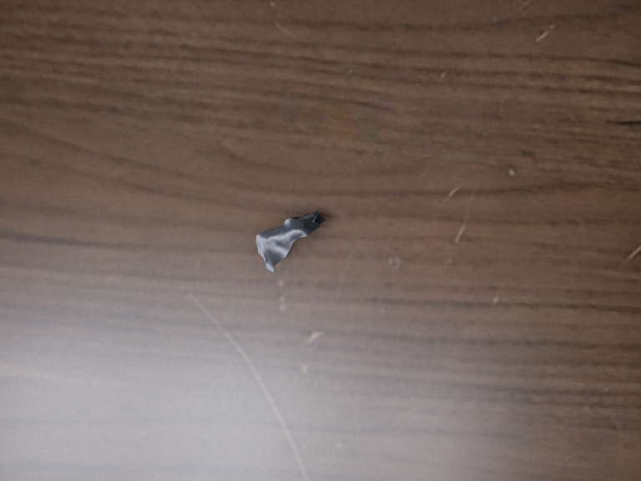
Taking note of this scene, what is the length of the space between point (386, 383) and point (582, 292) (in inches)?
3.19

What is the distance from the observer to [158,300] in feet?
1.014

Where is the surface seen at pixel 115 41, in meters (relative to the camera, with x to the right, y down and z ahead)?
(-0.076, -0.074, 0.315)

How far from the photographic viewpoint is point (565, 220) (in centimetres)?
31.7

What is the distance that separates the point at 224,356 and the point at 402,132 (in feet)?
0.349

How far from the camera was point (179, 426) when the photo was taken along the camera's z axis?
0.306 metres

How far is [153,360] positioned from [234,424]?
38mm

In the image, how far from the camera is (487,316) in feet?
1.029

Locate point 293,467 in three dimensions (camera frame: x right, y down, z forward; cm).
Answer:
(-1.0, 8.3, 30.7)

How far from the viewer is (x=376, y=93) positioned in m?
0.317

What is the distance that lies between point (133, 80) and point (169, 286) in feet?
0.256

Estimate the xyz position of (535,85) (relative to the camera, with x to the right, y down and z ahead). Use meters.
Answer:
(0.082, -0.059, 0.320)

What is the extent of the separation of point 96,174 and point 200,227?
0.141 ft

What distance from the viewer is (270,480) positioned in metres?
0.306

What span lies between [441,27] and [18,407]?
0.210 metres

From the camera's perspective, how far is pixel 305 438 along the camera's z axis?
308mm

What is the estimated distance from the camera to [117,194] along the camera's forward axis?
311 mm

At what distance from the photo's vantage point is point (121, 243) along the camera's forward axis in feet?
1.016
